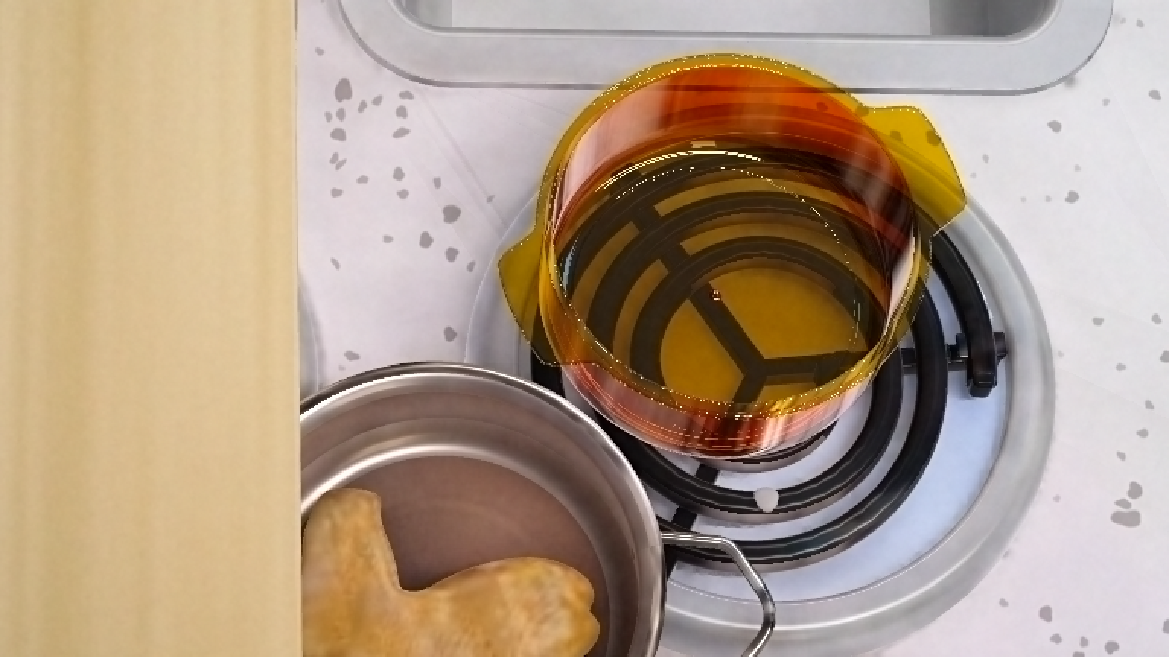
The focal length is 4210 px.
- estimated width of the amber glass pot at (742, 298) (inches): 3.3
